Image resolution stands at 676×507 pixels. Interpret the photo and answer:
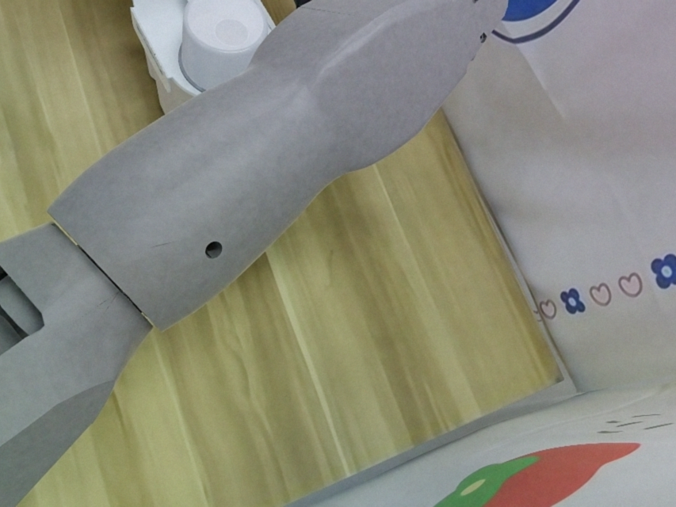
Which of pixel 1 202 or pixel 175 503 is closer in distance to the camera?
pixel 175 503

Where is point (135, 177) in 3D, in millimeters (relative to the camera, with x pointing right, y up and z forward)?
(-108, 41, 317)

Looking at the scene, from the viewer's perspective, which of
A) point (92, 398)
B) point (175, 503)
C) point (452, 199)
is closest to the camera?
point (92, 398)

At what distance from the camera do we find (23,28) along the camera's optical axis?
0.711 m

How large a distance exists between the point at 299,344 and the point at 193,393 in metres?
0.123

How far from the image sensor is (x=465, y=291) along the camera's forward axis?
0.721m

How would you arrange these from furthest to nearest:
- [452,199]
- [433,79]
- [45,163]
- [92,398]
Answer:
[452,199], [45,163], [433,79], [92,398]

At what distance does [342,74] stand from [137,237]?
153mm

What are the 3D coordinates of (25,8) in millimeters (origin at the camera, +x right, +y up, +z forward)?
(-374, 294, 720)

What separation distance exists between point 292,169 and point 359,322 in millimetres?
360

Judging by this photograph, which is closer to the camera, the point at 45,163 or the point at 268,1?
the point at 45,163

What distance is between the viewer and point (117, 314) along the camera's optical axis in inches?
12.42

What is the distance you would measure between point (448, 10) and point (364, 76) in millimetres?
81

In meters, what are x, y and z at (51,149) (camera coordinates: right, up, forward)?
(-0.320, 0.117, 0.671)

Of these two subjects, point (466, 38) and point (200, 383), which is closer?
point (466, 38)

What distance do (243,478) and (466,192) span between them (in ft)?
1.447

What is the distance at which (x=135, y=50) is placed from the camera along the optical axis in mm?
733

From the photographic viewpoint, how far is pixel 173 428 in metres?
0.604

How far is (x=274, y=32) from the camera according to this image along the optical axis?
1.307 ft

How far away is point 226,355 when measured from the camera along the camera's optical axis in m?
0.638

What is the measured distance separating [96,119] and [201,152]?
1.421 feet

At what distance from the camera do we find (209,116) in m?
0.336

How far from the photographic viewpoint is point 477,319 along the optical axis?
0.712m
